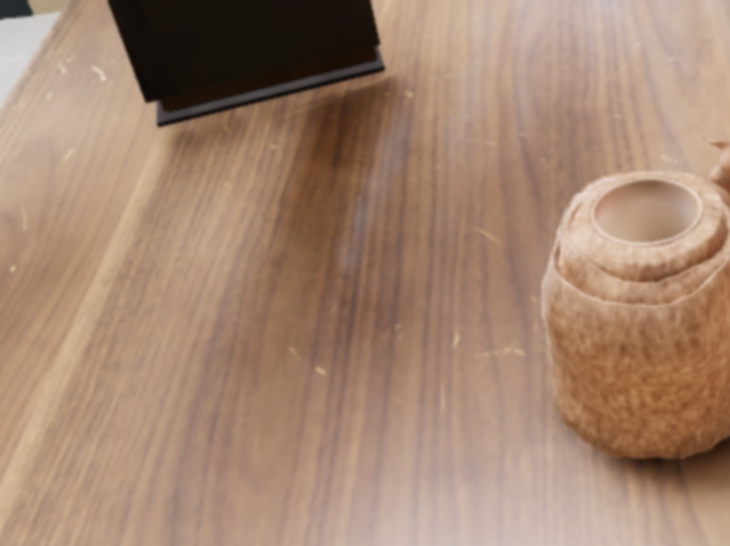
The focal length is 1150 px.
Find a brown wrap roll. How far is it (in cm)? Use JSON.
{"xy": [701, 305], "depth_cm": 33.5}
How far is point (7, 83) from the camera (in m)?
1.924
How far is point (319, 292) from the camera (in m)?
0.476
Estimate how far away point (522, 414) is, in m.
0.406
